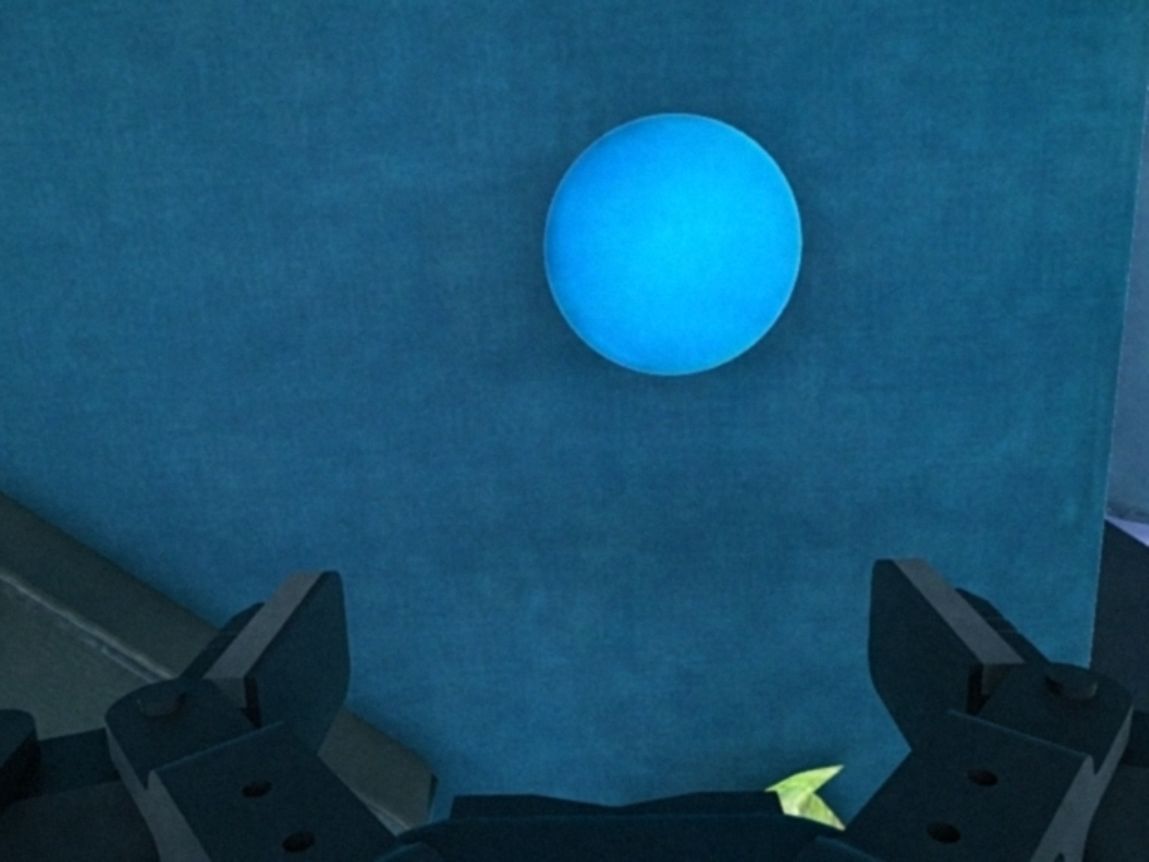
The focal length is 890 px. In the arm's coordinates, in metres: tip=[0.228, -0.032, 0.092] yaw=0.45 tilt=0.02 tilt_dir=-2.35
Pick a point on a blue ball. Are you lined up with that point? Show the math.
Blue ball: pixel (642, 265)
Where the gripper would land: (608, 425)
Gap right in the image ≈ 0.009 m
Gap up in the image ≈ 0.052 m
Image right, in the arm's axes = (cos(yaw), sin(yaw)) = (cos(0.45), sin(0.45)) = (0.900, 0.435)
Image up, in the arm's axes = (-sin(yaw), cos(yaw)) = (-0.435, 0.900)
Move = gap right * image right + gap up * image up = 0.009 * (0.900, 0.435) + 0.052 * (-0.435, 0.900) = (-0.015, 0.051) m
Target = tip + move = (0.228, -0.032) + (-0.015, 0.051) = (0.213, 0.019) m
Length of the move = sqrt((-0.015)^2 + 0.051^2) = 0.053 m
Lined up (within 0.02 m)? 0.053 >= 0.02, so no
